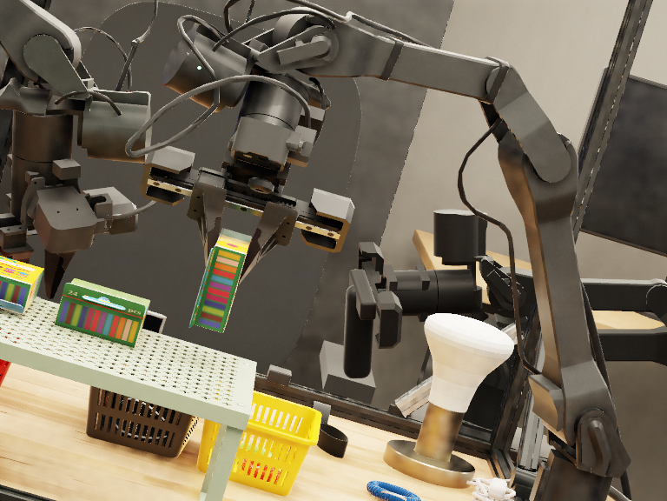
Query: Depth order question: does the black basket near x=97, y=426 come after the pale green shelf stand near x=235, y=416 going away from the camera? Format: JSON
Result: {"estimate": true}
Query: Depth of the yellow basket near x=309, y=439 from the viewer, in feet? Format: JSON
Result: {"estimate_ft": 6.4}
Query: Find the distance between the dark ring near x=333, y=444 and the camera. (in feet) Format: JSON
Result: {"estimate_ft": 7.2}
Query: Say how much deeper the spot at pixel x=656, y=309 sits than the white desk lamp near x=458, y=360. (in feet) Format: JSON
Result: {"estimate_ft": 1.3}
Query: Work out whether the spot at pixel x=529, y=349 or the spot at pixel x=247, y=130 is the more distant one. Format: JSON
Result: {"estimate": "spot at pixel x=529, y=349"}
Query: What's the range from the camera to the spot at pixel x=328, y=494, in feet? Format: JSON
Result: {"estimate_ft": 6.7}
